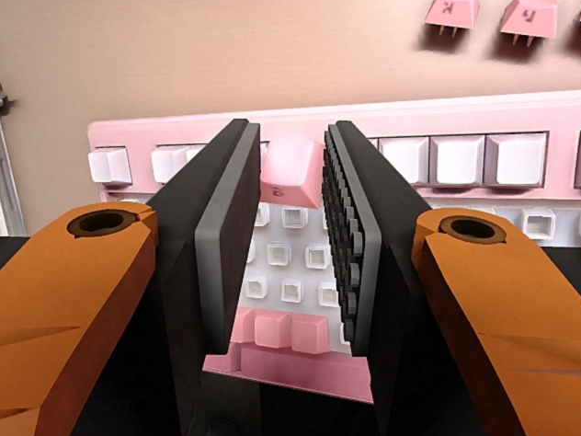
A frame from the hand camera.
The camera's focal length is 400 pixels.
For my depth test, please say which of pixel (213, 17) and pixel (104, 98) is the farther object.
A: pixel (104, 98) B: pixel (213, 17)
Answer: A
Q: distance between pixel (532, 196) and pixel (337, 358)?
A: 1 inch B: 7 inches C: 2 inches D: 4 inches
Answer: D
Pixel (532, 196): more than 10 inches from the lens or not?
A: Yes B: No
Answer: B
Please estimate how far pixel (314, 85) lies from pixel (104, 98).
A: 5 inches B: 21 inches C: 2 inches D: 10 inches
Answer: A
